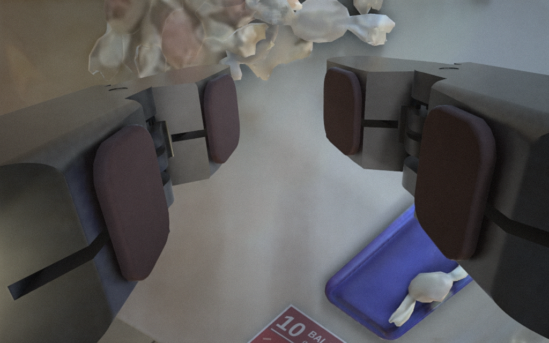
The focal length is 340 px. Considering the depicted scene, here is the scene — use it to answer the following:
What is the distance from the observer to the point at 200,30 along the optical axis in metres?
0.176

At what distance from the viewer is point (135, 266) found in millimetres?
64

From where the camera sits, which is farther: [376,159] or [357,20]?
[357,20]

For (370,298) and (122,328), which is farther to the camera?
(122,328)

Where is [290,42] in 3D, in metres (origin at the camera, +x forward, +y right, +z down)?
(0.190, 0.009, -0.073)

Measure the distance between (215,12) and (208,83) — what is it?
0.082m

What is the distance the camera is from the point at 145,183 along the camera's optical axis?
7.0 cm

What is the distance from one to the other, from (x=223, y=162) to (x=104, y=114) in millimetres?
59

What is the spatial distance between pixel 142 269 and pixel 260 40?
143 millimetres

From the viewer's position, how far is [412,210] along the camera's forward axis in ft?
0.740

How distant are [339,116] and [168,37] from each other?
0.108 m

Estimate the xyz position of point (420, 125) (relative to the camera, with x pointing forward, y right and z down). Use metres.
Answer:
(0.093, 0.041, -0.013)

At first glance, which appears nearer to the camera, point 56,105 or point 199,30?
point 56,105

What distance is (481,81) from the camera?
7.4cm

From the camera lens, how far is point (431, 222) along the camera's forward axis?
0.075 metres

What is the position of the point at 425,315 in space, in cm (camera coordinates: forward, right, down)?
(25.6, 11.6, 11.1)

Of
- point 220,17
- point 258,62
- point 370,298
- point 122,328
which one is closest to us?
point 220,17

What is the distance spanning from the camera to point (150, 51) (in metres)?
0.182

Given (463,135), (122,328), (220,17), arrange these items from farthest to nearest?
(122,328), (220,17), (463,135)

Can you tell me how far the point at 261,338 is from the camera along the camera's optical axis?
26.9 cm

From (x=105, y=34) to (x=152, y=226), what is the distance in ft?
0.507

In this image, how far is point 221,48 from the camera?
7.12 inches
